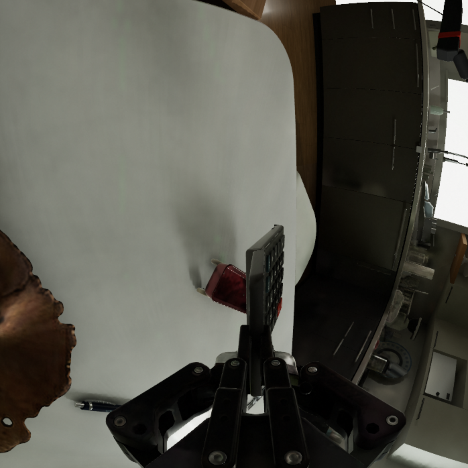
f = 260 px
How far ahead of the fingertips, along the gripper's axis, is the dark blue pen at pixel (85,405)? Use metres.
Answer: 0.008 m
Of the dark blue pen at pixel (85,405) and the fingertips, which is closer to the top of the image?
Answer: The fingertips
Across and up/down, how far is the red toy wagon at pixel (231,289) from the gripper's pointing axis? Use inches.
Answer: Left by 1.3 in / down by 1.8 in
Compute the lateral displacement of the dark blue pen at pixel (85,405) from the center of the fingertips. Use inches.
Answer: Left by 7.5 in
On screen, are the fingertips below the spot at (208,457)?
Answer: No
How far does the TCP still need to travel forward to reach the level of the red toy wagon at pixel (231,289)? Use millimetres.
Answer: 174 mm
